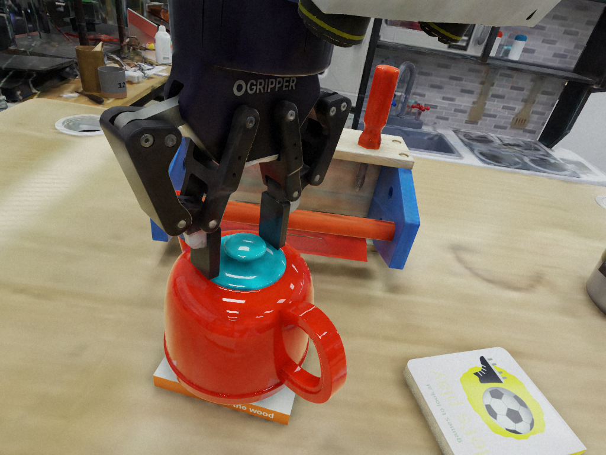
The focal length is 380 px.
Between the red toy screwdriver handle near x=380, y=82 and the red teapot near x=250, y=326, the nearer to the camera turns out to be the red teapot.
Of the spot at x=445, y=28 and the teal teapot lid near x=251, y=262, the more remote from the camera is the teal teapot lid near x=251, y=262.
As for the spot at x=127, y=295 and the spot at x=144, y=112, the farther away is the spot at x=127, y=295.
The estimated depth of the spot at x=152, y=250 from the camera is 39.1cm.
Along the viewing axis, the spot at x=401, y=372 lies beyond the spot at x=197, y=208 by 11.8cm.
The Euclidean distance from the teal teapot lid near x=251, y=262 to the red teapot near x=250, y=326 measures 4.2cm.
